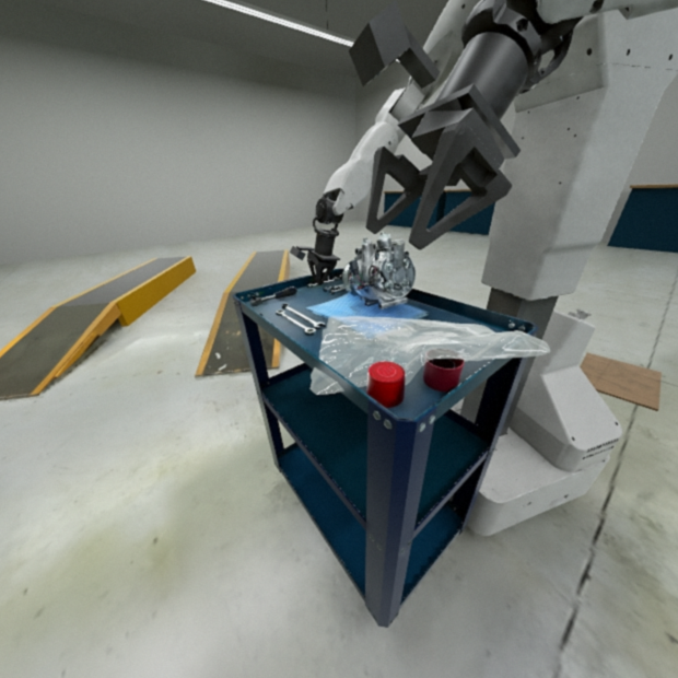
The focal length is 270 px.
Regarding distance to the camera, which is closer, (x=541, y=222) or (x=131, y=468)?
(x=541, y=222)

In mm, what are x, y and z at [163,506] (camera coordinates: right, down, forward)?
(-678, 649, 1049)

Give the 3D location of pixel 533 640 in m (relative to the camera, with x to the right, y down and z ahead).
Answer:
(0.509, 0.784, 0.688)

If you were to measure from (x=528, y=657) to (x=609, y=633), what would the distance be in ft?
0.778

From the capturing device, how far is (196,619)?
76.2 cm

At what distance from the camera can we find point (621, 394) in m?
1.437

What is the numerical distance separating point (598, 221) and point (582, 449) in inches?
24.71

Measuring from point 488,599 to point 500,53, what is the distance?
1.157 m

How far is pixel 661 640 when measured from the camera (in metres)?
0.674

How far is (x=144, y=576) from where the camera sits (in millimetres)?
857

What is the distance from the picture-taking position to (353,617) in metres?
0.746

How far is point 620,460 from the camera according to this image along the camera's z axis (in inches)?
43.73

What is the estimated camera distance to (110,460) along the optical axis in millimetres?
1249

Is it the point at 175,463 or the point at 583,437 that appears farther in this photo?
the point at 175,463

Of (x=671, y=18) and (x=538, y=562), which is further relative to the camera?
(x=538, y=562)

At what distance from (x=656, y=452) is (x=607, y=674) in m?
0.946

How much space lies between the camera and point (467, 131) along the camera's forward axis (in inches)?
6.86
